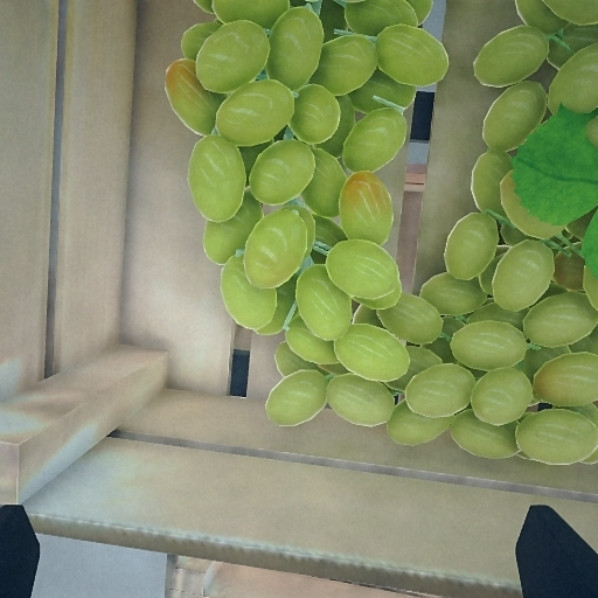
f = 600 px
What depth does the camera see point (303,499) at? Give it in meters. 0.193
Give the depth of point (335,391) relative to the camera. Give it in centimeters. 22.8
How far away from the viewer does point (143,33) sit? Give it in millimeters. 277
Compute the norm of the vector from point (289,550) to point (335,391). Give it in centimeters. 7.5
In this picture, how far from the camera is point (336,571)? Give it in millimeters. 160
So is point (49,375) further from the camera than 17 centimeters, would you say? yes
